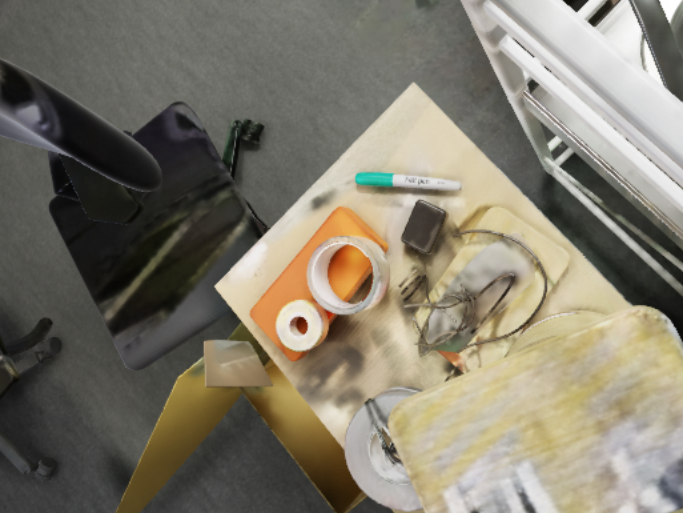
What's the camera depth reading for the faucet at x=654, y=31?
Answer:
656mm
Which one is more distant from the lens: the wooden board at x=623, y=380 or the black chair at x=159, y=229?
Answer:
The black chair
Next, the distance between the black chair at x=159, y=229 and the small tape roll at x=285, y=317.
Answer:
754mm
distance from camera to the small tape roll at x=285, y=317?
Answer:
870mm
please estimate depth for the surface at x=615, y=357
Answer:
521mm
How far off is the black power adapter at x=418, y=225 from the wooden board at x=623, y=380?
Answer:
366mm
Tell me which of the surface at x=481, y=227 and the surface at x=438, y=492 sits nearer to the lens.
Answer:
The surface at x=438, y=492
